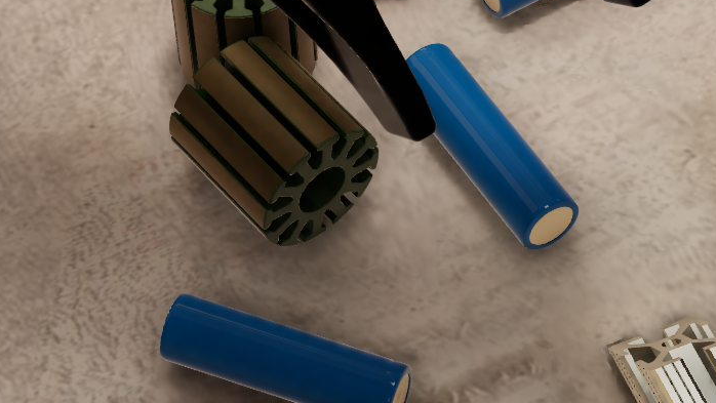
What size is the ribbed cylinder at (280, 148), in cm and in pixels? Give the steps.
True span ≈ 5.7 cm
Opposite edges: (200, 67), (345, 213)
Span in the image = √((345 − 200)² + (213 − 67)²) = 206 px
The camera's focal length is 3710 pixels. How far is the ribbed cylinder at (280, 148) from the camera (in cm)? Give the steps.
Depth = focal length × true span / span in the image = 3710 × 5.7 / 206 = 102.7 cm
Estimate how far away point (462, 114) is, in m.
1.017
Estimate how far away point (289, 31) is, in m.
1.034
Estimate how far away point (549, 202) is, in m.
0.995
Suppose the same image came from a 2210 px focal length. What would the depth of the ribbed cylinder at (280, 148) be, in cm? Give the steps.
Depth = focal length × true span / span in the image = 2210 × 5.7 / 206 = 61.2 cm
